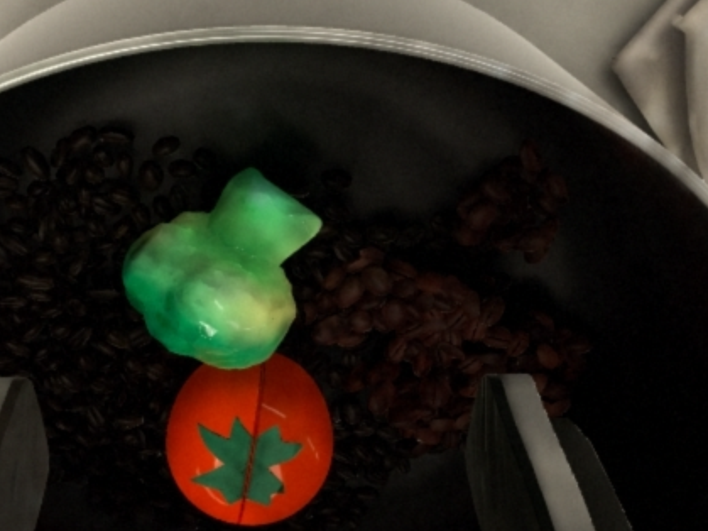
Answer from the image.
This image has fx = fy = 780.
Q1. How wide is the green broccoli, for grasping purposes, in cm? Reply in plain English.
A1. The green broccoli is roughly 4.6 cm across.

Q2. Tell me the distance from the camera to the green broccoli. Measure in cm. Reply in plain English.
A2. Measured from the camera, the green broccoli is 20.9 cm away.

